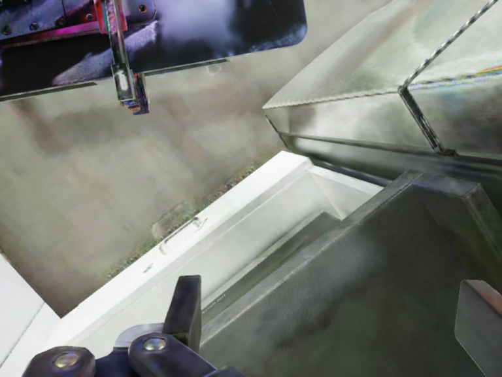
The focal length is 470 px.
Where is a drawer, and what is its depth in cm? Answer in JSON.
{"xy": [225, 209], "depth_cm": 109.8}
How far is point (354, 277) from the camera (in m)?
0.544
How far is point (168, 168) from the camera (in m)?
1.345
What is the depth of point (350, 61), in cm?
84.8
